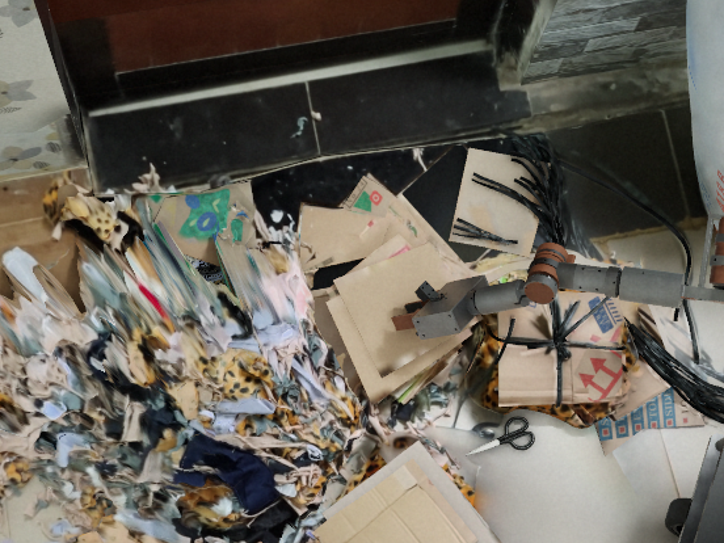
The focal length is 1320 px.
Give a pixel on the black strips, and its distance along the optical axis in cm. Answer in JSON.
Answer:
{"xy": [647, 345], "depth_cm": 249.6}

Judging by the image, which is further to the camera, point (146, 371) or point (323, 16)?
point (323, 16)

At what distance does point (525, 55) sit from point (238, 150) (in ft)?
1.941

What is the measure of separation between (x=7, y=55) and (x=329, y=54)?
74.6 centimetres

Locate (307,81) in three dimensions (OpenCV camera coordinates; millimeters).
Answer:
(-108, -377, 2626)

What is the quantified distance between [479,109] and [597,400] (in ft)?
2.072

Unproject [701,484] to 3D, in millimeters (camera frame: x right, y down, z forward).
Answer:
(556, 350, 2166)

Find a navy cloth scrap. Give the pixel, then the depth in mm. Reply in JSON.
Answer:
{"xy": [259, 476], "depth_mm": 2268}

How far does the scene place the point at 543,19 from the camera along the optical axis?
242.5 centimetres

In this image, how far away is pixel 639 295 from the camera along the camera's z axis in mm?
2177

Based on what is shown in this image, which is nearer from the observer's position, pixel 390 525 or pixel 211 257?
pixel 390 525

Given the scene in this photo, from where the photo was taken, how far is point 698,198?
2.632 metres

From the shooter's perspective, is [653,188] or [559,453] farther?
[653,188]

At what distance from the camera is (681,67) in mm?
2697

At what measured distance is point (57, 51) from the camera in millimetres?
2248

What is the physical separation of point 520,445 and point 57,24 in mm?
1127

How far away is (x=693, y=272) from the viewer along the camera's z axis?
258.3 centimetres

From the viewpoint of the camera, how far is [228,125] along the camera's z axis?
101.81 inches

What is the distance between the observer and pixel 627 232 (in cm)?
259.9
